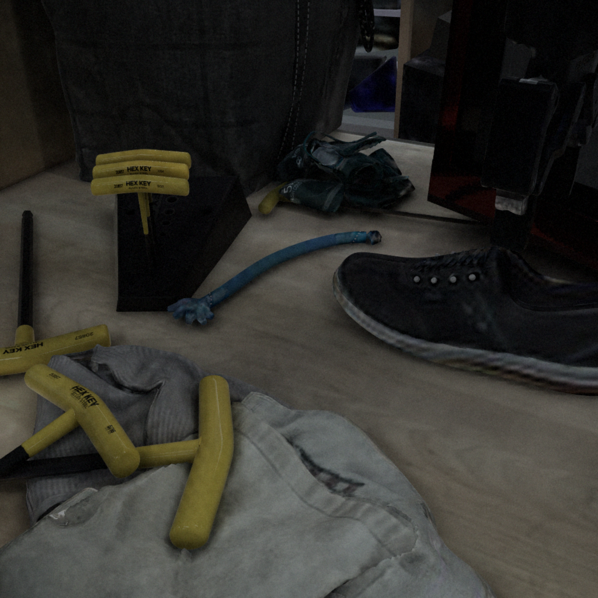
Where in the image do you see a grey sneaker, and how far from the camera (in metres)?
(469,291), 0.488 metres

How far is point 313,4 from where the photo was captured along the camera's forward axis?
0.75 meters

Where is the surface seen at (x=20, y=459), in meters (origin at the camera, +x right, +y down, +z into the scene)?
(-0.167, 0.096, 0.396)

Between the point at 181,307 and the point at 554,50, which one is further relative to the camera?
the point at 181,307

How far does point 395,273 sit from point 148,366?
8.29 inches

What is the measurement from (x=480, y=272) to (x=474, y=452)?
0.13 metres

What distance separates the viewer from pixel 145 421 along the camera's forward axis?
0.41m

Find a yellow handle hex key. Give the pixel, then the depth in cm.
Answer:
[216,449], 38.3 cm

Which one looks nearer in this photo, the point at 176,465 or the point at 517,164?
the point at 517,164

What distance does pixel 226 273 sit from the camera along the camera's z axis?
63.6 centimetres

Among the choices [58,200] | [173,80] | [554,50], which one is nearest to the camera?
[554,50]

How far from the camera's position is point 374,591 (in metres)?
0.30

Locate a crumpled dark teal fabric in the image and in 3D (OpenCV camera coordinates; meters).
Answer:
(385, 178), at (0.097, -0.135, 0.742)

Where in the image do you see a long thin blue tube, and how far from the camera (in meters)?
[203,307], 0.561 meters

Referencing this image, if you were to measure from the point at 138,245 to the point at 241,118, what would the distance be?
203 millimetres

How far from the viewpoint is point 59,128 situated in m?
0.87

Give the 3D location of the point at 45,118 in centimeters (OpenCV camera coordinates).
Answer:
(-32.2, -22.9, 84.1)

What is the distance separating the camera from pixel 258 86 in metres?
0.73

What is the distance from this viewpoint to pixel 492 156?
358 mm

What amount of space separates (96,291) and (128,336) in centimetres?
8.5

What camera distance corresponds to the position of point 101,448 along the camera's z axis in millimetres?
381
